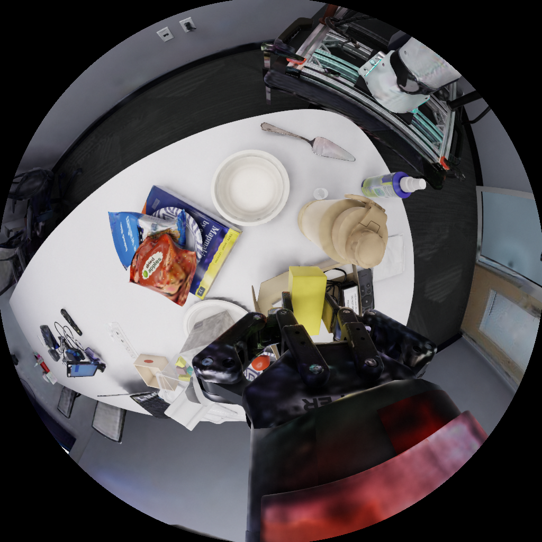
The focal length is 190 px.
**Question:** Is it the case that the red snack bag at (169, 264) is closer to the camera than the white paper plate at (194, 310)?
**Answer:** yes

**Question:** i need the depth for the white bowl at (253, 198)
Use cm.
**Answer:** 39.8 centimeters

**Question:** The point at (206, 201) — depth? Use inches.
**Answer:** 15.7 inches

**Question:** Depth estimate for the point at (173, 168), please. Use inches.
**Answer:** 14.5 inches

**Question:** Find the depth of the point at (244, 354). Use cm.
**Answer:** 10.0 centimeters

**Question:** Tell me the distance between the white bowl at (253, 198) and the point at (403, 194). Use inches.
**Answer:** 12.2 inches

